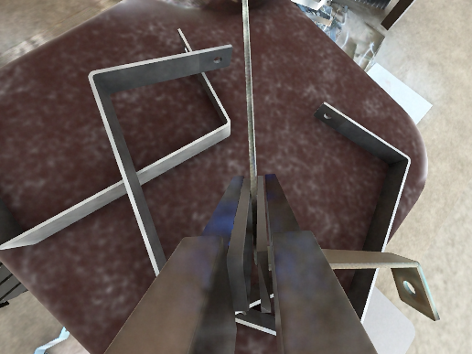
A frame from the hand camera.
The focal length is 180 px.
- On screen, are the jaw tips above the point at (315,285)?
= yes
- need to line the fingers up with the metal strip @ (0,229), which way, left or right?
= left
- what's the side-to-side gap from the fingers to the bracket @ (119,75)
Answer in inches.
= left by 2.9
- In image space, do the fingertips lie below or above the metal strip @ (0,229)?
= above
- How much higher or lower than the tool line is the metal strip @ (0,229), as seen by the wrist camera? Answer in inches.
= down by 1.1
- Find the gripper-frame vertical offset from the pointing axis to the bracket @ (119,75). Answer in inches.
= up by 1.9
